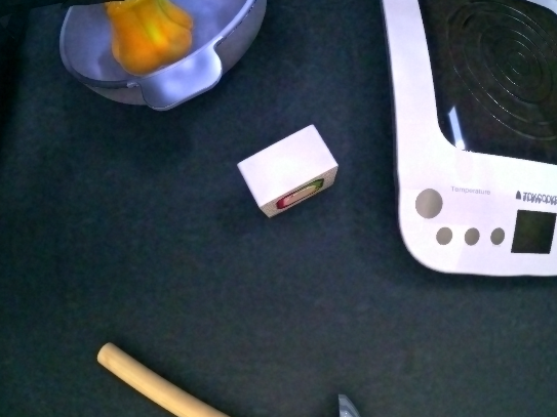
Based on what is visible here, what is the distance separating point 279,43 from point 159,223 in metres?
0.129

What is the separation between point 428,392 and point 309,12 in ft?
0.781

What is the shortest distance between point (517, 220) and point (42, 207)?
28.1 centimetres

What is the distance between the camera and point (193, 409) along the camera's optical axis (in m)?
0.144

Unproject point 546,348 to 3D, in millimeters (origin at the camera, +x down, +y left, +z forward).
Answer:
(83, -165, 143)

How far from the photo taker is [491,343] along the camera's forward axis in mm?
149

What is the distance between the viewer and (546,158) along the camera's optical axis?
128 mm

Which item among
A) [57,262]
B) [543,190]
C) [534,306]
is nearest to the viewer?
[543,190]

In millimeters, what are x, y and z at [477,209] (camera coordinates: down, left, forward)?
(0, -90, 131)

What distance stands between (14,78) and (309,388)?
1.082 feet

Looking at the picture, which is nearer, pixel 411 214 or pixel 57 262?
pixel 411 214

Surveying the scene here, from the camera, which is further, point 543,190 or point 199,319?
point 199,319

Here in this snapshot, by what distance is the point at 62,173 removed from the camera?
0.619 ft

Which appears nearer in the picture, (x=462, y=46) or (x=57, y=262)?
(x=462, y=46)

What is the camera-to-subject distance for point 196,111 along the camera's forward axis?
0.605 ft

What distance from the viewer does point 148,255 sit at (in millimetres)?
174

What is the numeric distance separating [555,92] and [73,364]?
1.096 ft

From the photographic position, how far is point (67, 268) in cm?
17.8

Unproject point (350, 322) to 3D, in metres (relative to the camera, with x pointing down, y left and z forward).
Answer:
(0.058, -0.037, 0.159)

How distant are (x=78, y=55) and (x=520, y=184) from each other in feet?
0.815

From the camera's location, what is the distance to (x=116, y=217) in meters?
0.180

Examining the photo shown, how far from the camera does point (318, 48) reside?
0.602 ft

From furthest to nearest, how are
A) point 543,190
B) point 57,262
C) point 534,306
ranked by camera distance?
1. point 57,262
2. point 534,306
3. point 543,190
